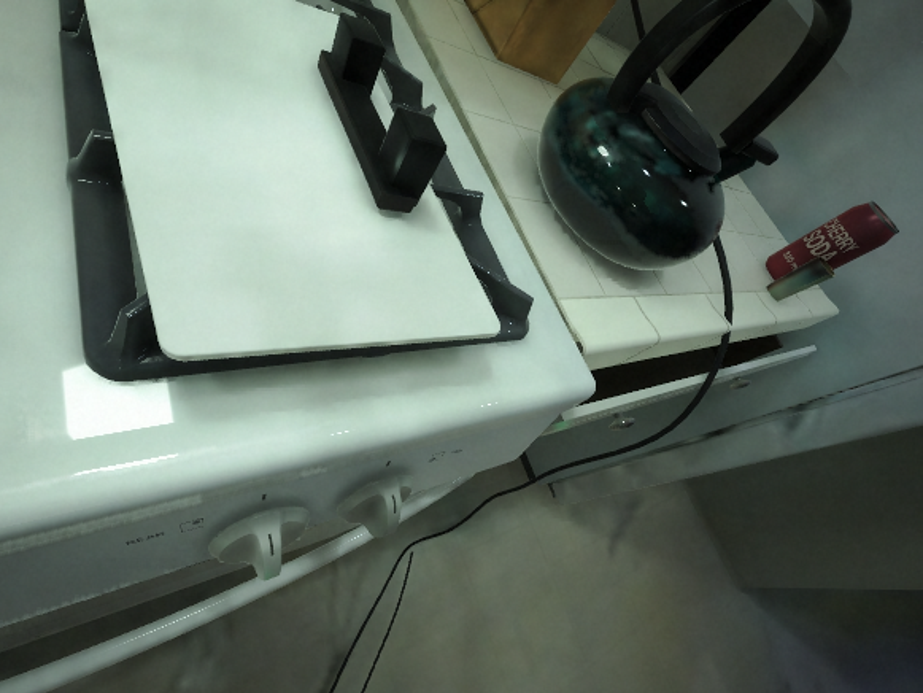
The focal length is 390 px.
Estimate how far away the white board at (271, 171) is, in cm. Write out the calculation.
Physical size: about 15.3 cm
Opposite edges: (128, 203), (441, 135)
Size in pixels = sqrt((441 - 128)^2 + (203 - 135)^2) = 320 px
Distance from the camera = focal length * physical size / size in pixels = 390 * 15.3 / 320 = 18.6 cm
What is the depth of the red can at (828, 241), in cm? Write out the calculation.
Physical size: about 6.2 cm
Opposite edges: (820, 225), (840, 265)
Size in pixels = sqrt((840 - 820)^2 + (265 - 225)^2) = 45 px
Distance from the camera = focal length * physical size / size in pixels = 390 * 6.2 / 45 = 53.7 cm
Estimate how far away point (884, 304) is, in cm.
66.4
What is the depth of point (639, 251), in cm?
35.1
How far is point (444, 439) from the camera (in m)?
0.250
